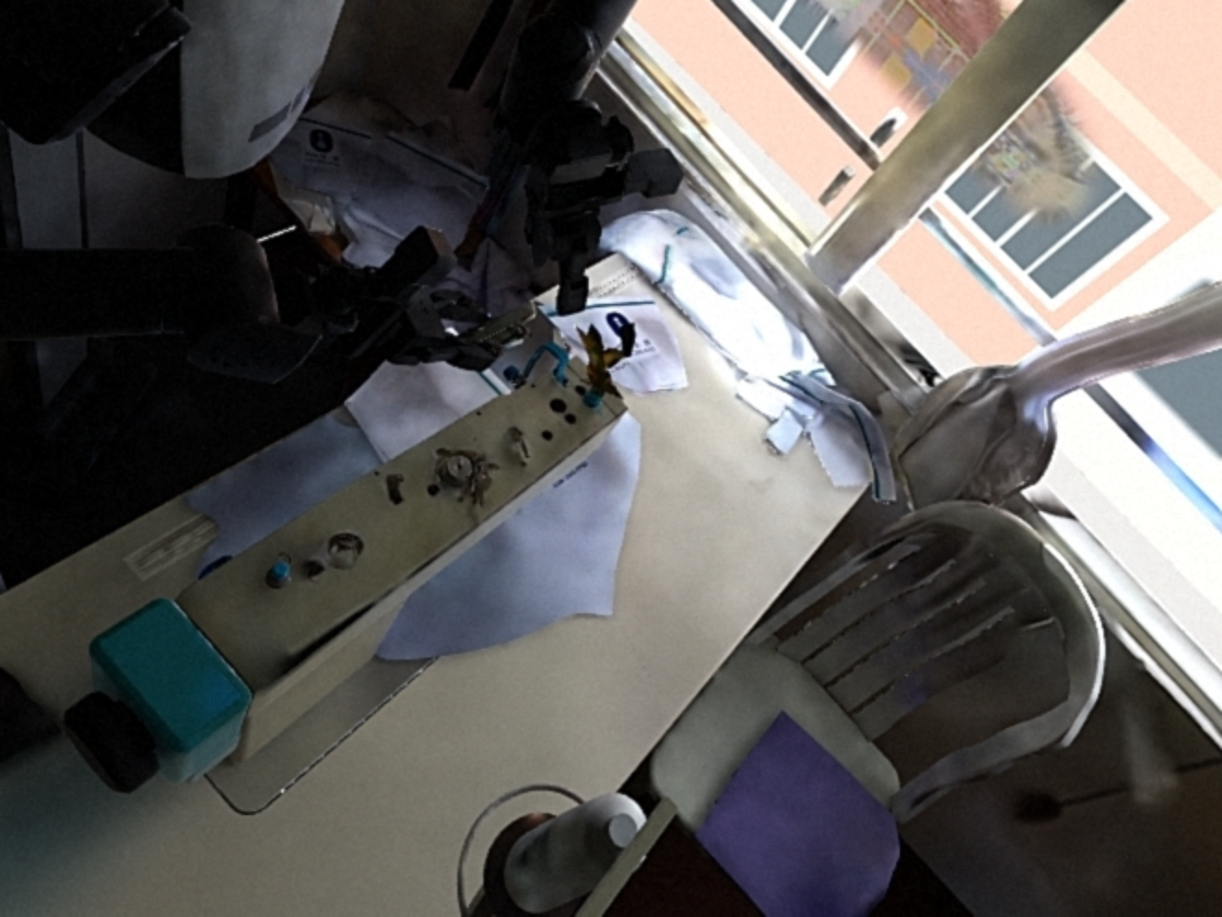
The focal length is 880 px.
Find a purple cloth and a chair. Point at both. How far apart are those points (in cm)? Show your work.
Purple cloth: at (843, 854), depth ≈ 139.1 cm
Chair: at (1032, 593), depth ≈ 140.6 cm
Difference across the image ≈ 50.7 cm
Depth difference = 140.6 − 139.1 = 1.5 cm
Distance = √(difference across the image² + depth difference²) = √(50.7² + 1.5²) = 50.7 cm
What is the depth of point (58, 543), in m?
1.247
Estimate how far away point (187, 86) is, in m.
0.684
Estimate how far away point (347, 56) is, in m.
1.739
